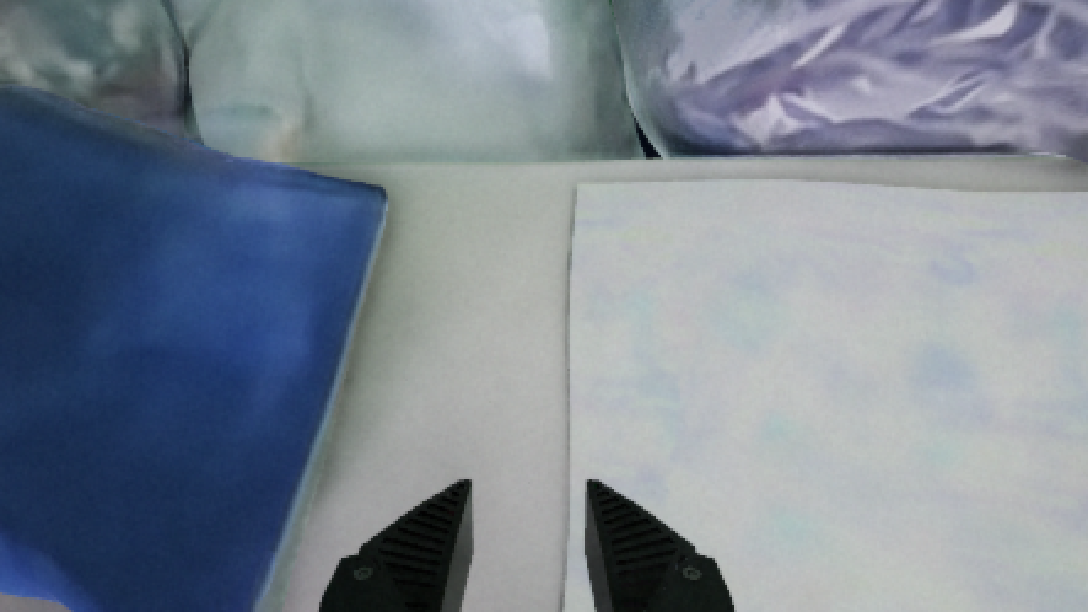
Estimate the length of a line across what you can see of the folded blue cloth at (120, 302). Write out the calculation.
Actual size ≈ 20.3 cm
Edges: (37, 599), (169, 132)
Apparent size = √((169 − 37)² + (599 − 132)²) = 485 px
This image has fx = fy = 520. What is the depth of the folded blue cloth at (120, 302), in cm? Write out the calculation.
Distance = focal length × actual size ÷ apparent size = 520 × 20.3 ÷ 485 = 21.8 cm
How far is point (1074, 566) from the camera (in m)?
0.225
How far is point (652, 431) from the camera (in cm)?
24.6
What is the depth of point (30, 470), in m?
0.212
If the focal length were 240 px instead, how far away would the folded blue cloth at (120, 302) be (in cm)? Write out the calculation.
Distance = focal length × actual size ÷ apparent size = 240 × 20.3 ÷ 485 = 10.0 cm
